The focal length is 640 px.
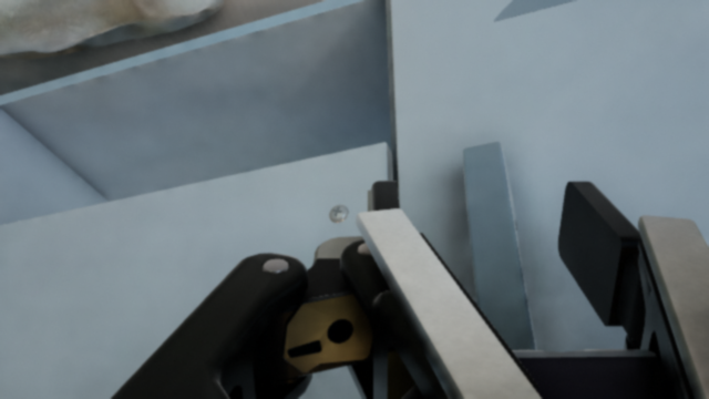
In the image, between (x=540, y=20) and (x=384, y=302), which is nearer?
(x=384, y=302)

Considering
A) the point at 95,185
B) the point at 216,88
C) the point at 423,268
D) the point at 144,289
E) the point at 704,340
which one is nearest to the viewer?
the point at 704,340

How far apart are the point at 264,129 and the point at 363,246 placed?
276mm

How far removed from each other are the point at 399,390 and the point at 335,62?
0.865 feet

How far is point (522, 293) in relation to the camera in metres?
0.161

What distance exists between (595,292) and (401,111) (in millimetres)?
121

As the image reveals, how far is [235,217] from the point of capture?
249 mm

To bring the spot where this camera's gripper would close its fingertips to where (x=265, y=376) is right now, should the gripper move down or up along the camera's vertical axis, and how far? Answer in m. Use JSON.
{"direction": "down", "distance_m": 0.030}

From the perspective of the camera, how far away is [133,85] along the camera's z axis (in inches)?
14.24

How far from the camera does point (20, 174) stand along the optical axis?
0.381 meters

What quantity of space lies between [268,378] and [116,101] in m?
0.290

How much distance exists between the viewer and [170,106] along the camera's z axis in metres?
0.376

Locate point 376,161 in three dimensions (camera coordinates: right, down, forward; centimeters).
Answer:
(0.8, -1.4, 24.1)

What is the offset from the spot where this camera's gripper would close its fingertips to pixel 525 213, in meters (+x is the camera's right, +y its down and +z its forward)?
(0.022, 0.001, 0.032)

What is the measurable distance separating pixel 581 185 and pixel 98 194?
36.8 centimetres

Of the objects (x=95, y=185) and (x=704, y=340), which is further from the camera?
(x=95, y=185)

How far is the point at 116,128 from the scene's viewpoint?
391mm

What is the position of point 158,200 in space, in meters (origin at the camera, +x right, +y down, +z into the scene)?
(-0.082, 0.000, 0.269)

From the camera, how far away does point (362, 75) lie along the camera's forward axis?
0.355 meters

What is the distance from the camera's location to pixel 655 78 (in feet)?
0.715

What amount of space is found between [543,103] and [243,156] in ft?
0.761

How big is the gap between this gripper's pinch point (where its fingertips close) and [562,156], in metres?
0.056

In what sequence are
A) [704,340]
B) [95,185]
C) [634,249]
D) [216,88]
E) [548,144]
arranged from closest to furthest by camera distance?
[704,340] → [634,249] → [548,144] → [216,88] → [95,185]

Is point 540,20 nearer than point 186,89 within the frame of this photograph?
Yes

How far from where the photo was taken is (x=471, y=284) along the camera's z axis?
19.8 centimetres

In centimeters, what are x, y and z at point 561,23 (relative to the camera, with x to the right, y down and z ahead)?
(7.9, -6.8, 24.6)

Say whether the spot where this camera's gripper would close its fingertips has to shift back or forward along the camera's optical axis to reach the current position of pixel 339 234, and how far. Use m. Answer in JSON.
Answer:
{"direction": "forward", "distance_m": 0.054}
